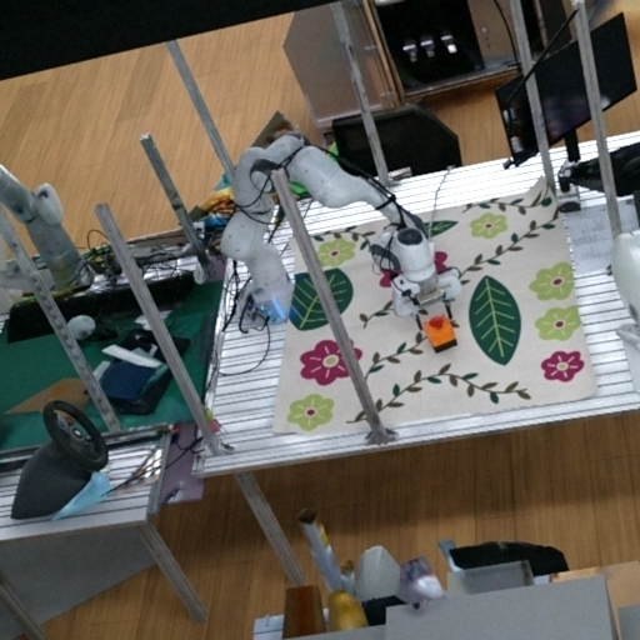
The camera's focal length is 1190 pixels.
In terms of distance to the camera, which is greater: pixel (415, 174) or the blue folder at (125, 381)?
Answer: pixel (415, 174)
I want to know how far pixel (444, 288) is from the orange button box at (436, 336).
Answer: 16 centimeters
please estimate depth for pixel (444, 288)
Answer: 336 centimeters
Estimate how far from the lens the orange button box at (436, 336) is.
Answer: 343 centimeters
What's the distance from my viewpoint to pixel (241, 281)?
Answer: 400 centimeters
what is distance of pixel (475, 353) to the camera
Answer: 343 centimeters
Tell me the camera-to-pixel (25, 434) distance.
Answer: 384 centimeters
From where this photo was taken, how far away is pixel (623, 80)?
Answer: 380 centimeters
